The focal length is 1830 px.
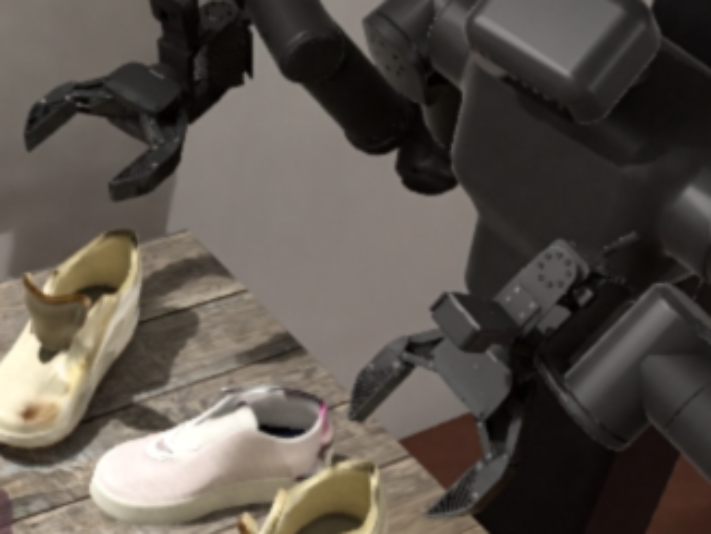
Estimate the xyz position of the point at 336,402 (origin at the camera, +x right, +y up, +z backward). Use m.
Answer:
(-0.020, -0.144, -1.945)

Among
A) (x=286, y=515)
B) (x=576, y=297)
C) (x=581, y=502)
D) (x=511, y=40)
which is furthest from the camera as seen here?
(x=581, y=502)

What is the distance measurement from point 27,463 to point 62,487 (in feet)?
0.15

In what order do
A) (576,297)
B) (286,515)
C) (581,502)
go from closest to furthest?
(576,297) < (286,515) < (581,502)

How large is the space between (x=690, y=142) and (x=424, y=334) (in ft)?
0.96

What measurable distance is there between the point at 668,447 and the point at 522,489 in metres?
0.17

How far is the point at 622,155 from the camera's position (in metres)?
1.60

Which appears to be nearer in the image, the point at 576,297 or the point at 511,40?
the point at 576,297

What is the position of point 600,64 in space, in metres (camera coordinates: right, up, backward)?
(0.205, 0.170, -1.539)

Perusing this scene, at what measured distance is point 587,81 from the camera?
1.54 metres

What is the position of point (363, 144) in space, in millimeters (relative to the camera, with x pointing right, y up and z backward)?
(9, 138, -2070)

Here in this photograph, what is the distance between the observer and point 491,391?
4.915 ft

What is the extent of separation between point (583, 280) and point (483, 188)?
317 mm

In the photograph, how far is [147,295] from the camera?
201.8 cm

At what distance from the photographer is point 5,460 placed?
1767 mm

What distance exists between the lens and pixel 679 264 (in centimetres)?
169.7

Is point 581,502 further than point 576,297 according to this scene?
Yes

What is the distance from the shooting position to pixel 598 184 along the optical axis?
1632 mm

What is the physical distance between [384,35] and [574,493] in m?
0.59

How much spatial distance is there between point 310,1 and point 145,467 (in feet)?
1.73

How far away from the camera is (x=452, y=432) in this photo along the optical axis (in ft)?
10.84

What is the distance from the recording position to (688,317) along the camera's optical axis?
1.43 m
